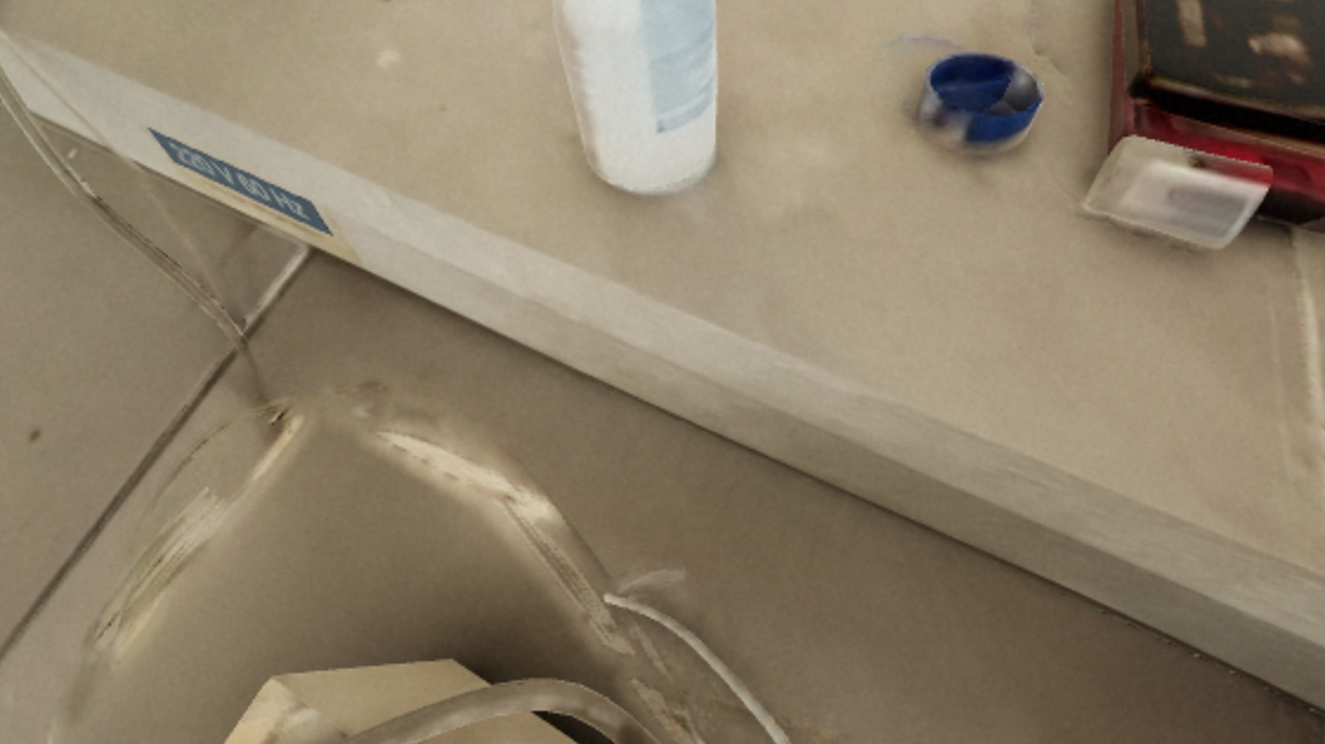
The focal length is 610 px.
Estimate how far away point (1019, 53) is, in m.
0.243
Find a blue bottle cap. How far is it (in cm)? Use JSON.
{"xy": [995, 102], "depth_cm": 22.7}
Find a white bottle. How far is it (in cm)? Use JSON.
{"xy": [629, 46], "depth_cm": 17.0}
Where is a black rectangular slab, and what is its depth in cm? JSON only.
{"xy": [1196, 20], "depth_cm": 20.5}
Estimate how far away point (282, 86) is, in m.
0.272
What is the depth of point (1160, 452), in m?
0.155
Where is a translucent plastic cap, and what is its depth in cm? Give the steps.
Location: (1184, 199)
Opposite edges: (1165, 233), (1192, 149)
Apparent size = sqrt((1192 - 1165)^2 + (233 - 149)^2) = 88 px
Real size: about 2.4 cm
Depth = focal length * real size / apparent size = 610 * 2.4 / 88 = 16.6 cm
